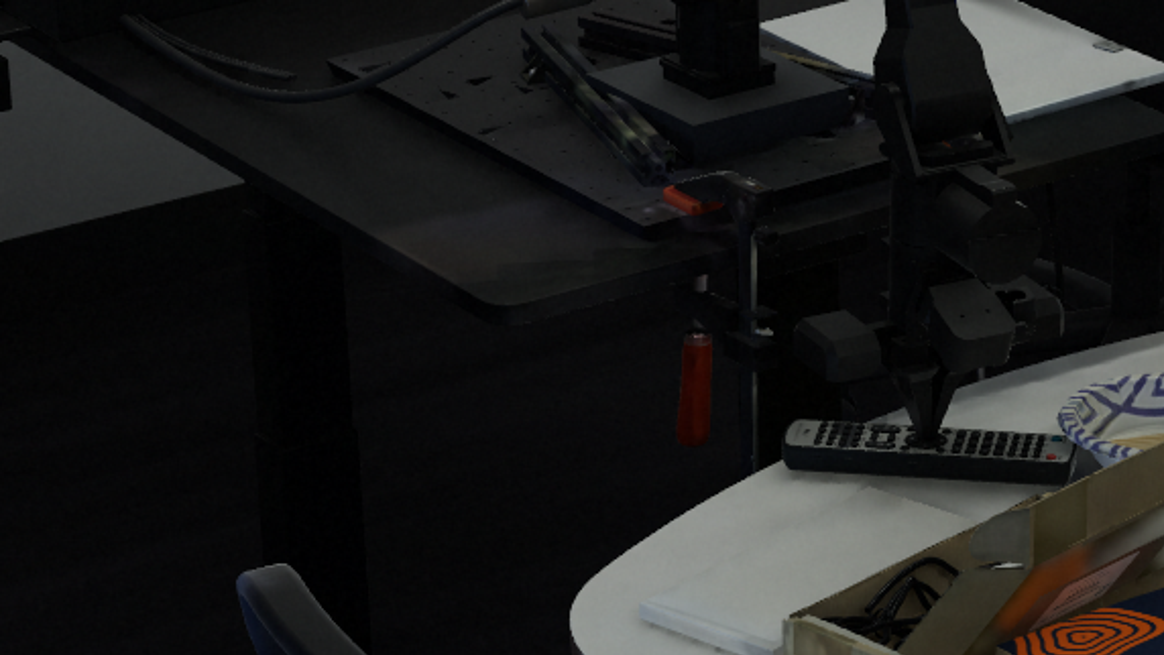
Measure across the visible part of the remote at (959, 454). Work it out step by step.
Actual span ≈ 20.6 cm
Opposite edges: (781, 443), (1076, 462)
Apparent span = √((1076 - 781)² + (462 - 443)²) = 296 px
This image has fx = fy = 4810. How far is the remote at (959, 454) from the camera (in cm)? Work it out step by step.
Depth = focal length × actual span / apparent span = 4810 × 20.6 / 296 = 334.8 cm
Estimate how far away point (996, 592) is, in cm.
292.1
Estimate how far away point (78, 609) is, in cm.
491.5
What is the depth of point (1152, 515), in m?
3.003
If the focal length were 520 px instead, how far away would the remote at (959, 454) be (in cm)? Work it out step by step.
Depth = focal length × actual span / apparent span = 520 × 20.6 / 296 = 36.2 cm
